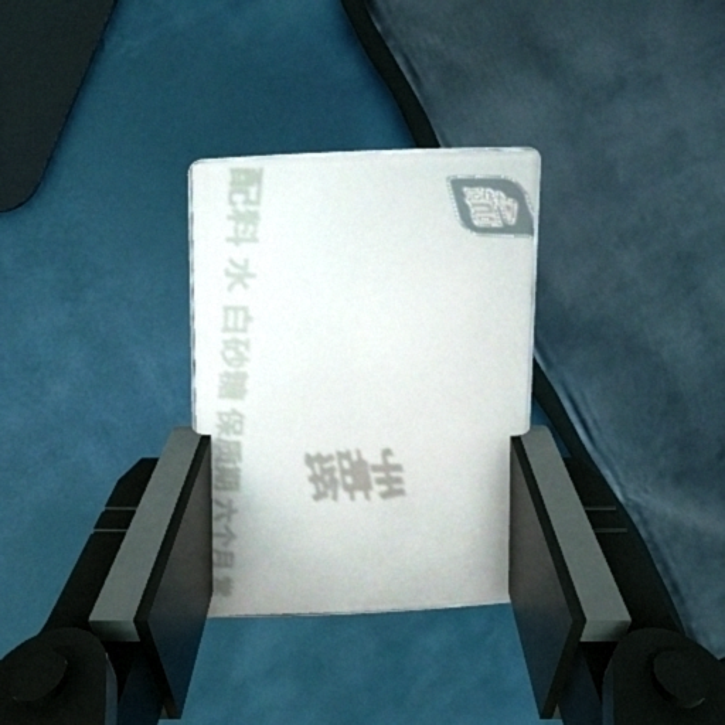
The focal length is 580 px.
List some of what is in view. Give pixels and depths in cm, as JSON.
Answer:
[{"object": "white rectangular box", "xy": [303, 358], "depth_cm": 9.0}]

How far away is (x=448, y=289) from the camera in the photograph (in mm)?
89

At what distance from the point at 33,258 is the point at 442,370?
176 mm

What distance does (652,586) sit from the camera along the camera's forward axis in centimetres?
7.3

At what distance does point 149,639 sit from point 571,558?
51 mm

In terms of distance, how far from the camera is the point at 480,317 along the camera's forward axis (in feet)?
0.29

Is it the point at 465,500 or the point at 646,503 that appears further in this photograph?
the point at 646,503

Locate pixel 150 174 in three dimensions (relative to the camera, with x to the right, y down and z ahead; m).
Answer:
(-0.074, -0.066, 0.202)

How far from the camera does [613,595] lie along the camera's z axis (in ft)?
0.22

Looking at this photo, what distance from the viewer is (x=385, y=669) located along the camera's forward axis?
0.690 feet

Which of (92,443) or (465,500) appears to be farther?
(92,443)

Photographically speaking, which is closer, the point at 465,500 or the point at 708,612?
the point at 465,500

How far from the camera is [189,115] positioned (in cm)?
20.1

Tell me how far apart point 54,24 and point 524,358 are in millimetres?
204

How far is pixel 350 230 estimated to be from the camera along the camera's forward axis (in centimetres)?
8.8

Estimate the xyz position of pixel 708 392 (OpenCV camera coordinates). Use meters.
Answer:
(0.120, 0.011, 0.200)

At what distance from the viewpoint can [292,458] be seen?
0.297 ft

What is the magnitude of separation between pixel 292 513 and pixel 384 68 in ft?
0.54
